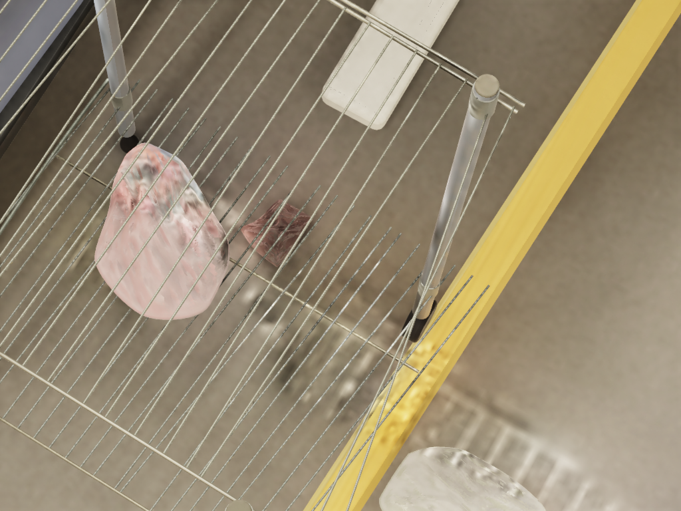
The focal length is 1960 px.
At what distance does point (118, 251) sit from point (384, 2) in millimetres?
421

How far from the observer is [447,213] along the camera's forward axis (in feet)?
5.05

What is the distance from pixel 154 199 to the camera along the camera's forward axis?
1.70 metres

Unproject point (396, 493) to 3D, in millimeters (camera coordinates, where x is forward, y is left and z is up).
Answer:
(1782, -51, -217)

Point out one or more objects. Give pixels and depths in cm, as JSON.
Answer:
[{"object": "grey metal rack", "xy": [417, 318], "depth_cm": 182.6}]

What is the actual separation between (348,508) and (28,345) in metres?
0.56

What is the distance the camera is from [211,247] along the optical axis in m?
1.70

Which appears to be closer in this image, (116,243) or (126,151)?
(116,243)

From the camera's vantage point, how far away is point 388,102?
6.281ft

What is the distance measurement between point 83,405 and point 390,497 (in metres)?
0.57

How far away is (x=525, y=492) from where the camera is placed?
70.40 inches

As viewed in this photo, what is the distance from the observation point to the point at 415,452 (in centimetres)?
179.8

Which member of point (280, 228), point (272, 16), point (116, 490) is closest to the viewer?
point (272, 16)

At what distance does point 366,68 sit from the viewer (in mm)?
1924

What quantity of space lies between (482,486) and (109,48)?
518mm

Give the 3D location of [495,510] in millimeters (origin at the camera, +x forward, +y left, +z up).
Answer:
(1780, -141, -231)

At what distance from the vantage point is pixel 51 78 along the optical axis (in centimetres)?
177.8

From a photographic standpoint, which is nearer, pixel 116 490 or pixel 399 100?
pixel 116 490
